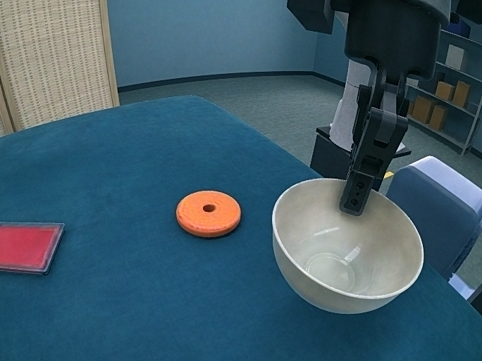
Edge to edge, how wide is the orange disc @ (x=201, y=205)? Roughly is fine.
approx. 3 inches

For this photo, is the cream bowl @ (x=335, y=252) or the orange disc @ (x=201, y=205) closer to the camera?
the cream bowl

